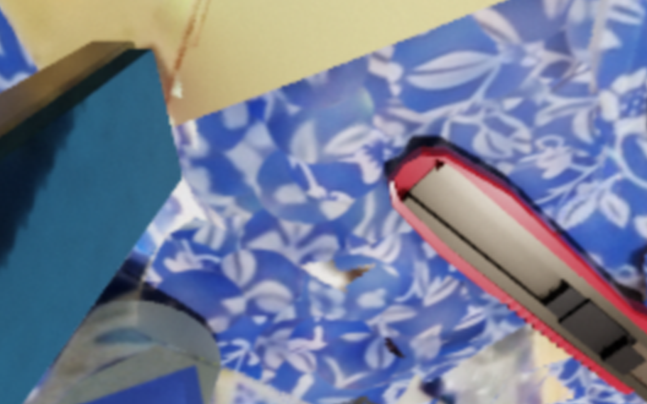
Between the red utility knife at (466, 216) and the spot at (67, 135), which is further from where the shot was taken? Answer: the red utility knife at (466, 216)
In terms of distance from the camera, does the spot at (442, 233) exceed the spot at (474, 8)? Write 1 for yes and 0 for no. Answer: 1
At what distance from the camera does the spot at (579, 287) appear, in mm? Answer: 184 millimetres
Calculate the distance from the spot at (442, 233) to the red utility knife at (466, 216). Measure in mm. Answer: 10 millimetres
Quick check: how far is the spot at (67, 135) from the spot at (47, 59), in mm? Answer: 118 millimetres
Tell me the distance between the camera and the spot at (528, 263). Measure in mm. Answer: 185 millimetres
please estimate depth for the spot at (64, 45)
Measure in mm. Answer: 164 millimetres
